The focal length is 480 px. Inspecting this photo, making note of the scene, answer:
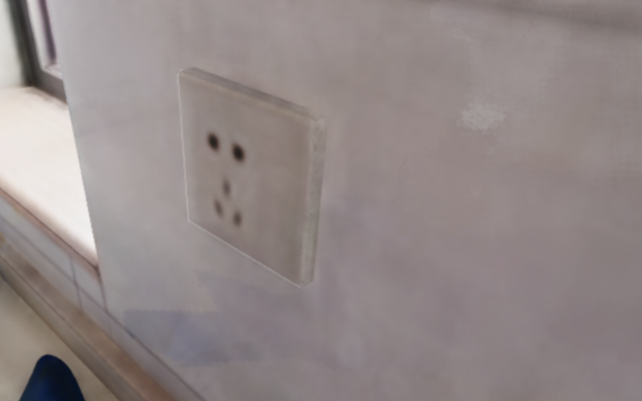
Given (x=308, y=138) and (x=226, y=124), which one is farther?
(x=226, y=124)

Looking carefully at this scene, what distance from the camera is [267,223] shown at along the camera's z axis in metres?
0.222

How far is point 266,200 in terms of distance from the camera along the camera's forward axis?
217 mm

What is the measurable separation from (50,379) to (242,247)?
12.41 inches

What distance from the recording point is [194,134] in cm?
23.3

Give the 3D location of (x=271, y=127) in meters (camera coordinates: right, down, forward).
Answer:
(-0.020, -0.030, 0.198)

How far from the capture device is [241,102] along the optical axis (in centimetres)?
20.4

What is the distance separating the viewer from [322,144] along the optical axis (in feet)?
0.624

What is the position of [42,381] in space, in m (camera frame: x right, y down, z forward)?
(-0.250, 0.162, 0.431)

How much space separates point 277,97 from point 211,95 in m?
0.035

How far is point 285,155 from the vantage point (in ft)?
0.651

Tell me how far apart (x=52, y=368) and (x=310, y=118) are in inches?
16.00

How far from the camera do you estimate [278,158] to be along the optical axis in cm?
20.2

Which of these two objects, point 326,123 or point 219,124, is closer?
point 326,123

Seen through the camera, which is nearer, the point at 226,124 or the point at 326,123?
the point at 326,123

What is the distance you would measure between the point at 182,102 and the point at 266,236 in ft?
0.249

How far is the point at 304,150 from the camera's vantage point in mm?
191
